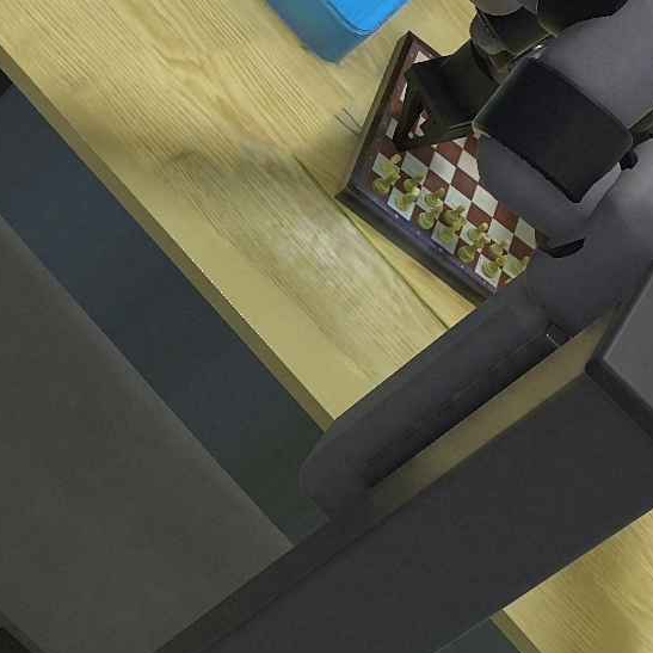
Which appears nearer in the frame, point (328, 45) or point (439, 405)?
point (439, 405)

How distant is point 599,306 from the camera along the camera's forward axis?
1.897 meters

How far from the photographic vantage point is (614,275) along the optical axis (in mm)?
1877

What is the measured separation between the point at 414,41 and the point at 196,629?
27.65 inches

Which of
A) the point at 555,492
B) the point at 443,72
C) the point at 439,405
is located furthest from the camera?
the point at 443,72

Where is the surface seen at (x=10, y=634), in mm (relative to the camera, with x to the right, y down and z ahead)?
(-306, 297, 2666)

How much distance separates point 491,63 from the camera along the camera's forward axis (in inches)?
93.52

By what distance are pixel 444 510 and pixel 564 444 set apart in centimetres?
11.5

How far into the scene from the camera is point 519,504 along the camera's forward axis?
183.3 centimetres

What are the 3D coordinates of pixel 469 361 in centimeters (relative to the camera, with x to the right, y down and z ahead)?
(10.2, 2.5, 196.4)

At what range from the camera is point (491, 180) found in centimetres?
187.5

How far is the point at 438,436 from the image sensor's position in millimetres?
1989

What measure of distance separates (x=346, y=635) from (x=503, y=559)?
15.9 centimetres

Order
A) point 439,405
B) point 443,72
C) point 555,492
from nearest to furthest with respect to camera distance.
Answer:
point 555,492 < point 439,405 < point 443,72

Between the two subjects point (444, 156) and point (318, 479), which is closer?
point (318, 479)

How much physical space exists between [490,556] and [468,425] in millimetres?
97

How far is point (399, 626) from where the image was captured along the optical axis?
76.44 inches

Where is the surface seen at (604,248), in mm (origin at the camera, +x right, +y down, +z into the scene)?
(188, -53, 1870)

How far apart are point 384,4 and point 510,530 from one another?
888 millimetres

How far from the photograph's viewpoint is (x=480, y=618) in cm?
190.6

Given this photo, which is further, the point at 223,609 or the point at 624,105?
the point at 223,609

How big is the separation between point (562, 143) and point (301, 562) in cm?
37.8

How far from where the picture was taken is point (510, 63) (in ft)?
7.627
